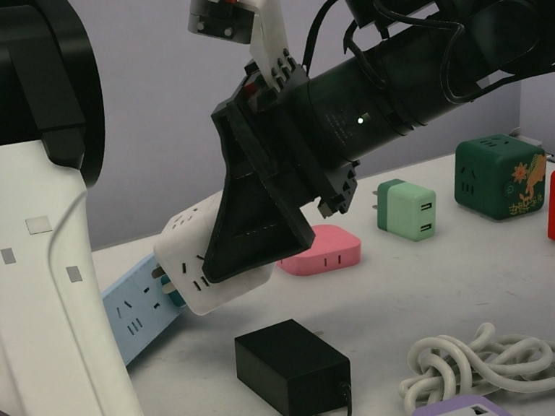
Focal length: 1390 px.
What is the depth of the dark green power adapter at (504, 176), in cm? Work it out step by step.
Real span ≈ 7.7 cm
Opposite edges: (454, 175), (545, 178)
Span in the image = sqrt((545 - 454)^2 + (178 - 175)^2) = 91 px
Distance from the camera = focal length * real span / span in the image = 1390 * 7.7 / 91 = 117.6 cm
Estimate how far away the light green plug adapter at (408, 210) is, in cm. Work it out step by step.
Real span ≈ 5.1 cm
Opposite edges: (377, 200), (435, 220)
Span in the image = sqrt((435 - 377)^2 + (220 - 200)^2) = 61 px
Distance from the camera = focal length * real span / span in the image = 1390 * 5.1 / 61 = 116.2 cm
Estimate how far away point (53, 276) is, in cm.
38.6
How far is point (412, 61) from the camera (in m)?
0.803
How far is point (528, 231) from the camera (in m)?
1.147
